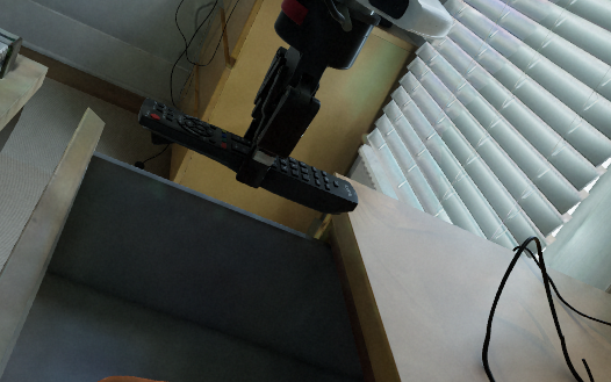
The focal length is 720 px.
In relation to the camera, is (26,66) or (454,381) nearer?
(454,381)

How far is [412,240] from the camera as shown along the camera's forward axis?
75.1cm

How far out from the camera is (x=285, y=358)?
870 millimetres

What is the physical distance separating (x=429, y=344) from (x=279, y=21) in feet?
0.94

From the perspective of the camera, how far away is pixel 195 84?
2536 millimetres

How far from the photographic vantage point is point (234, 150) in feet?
2.02

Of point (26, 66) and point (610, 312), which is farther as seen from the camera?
point (610, 312)

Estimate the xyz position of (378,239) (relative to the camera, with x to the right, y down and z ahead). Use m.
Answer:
(0.071, 0.048, 0.707)

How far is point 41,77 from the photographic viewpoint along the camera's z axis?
79.4 cm

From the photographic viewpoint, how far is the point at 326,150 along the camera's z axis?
215.1 cm

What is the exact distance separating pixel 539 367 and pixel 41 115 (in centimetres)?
202.6

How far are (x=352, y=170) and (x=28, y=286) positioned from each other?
1729 mm

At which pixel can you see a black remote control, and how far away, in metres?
[229, 155], 0.609 metres

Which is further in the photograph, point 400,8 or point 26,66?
point 26,66

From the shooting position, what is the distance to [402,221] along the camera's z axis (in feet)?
2.58

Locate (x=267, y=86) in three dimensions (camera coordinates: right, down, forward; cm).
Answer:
(-3.3, -9.1, 62.8)

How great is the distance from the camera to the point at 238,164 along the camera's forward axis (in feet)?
2.02

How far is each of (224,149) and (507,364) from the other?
0.30 meters
